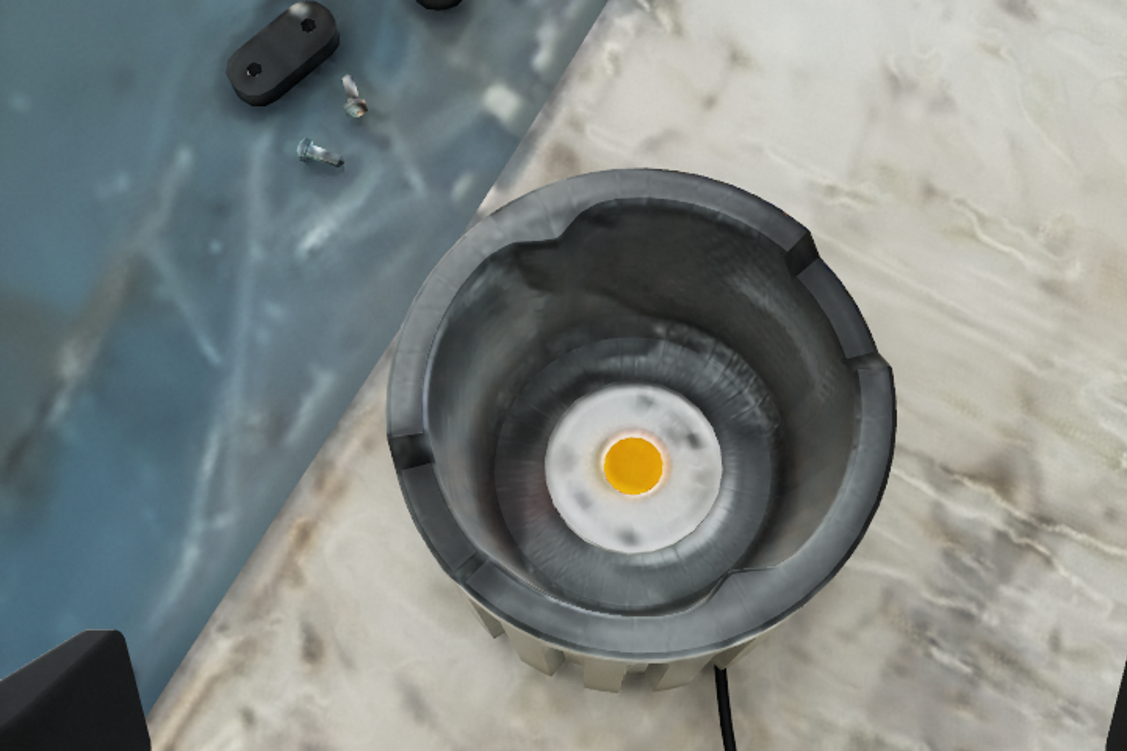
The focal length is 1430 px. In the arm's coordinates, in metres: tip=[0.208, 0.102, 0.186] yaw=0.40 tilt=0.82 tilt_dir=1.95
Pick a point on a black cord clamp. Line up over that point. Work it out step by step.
Black cord clamp: at (302, 38)
Going straight down, the gripper lands at: (607, 748)
Offset right in the image ~ -0.052 m
Offset up in the image ~ 0.118 m
Image right, in the arm's axes = (cos(yaw), sin(yaw)) = (cos(0.40), sin(0.40)) = (0.921, 0.389)
Image up, in the arm's axes = (-sin(yaw), cos(yaw)) = (-0.389, 0.921)
Move = offset right * image right + offset up * image up = -0.052 * (0.921, 0.389) + 0.118 * (-0.389, 0.921) = (-0.094, 0.088) m
New position = tip + move = (0.208, 0.102) + (-0.094, 0.088) = (0.114, 0.190) m
Length of the move = sqrt((-0.094)**2 + 0.088**2) = 0.129 m
Lined up before the move (within 0.02 m)? 0.129 >= 0.02, so no
